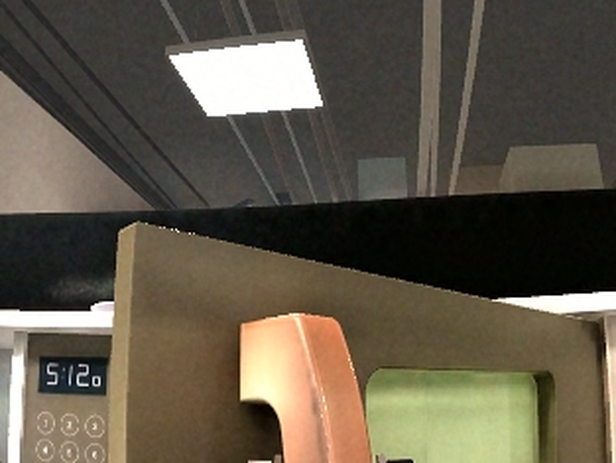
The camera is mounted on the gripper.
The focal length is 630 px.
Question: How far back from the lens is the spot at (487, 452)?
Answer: 21.5 cm.

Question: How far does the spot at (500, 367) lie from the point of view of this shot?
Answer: 21.5 cm.

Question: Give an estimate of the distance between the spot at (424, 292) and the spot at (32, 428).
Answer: 24.0 cm.

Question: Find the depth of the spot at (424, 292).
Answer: 19.4 cm.

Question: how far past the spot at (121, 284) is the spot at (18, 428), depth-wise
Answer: 18.0 cm.

